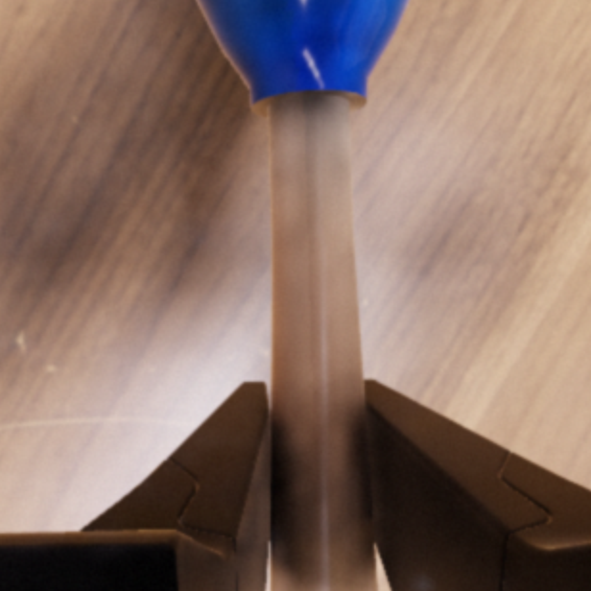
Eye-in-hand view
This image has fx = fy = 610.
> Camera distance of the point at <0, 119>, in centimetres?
approx. 17.0 centimetres
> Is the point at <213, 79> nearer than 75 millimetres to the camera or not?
no
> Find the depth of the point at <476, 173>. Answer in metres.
approx. 0.188 metres
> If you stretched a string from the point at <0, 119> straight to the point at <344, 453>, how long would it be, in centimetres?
approx. 14.7 centimetres
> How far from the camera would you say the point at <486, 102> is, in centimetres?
approx. 18.7 centimetres
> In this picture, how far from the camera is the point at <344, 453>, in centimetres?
approx. 8.6 centimetres
